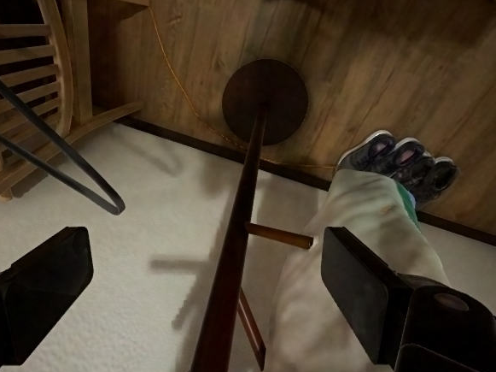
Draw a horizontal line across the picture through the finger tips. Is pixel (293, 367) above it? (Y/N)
N.
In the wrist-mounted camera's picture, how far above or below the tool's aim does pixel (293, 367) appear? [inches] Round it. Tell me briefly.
Looks like 7 inches down.
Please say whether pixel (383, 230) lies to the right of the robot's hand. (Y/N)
Y.
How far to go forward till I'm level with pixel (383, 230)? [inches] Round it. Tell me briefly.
6 inches or so.
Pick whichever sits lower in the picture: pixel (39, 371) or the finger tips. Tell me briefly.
In the picture, pixel (39, 371) appears lower than the finger tips.
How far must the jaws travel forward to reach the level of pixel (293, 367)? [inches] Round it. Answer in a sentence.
Pixel (293, 367) is 4 inches ahead.
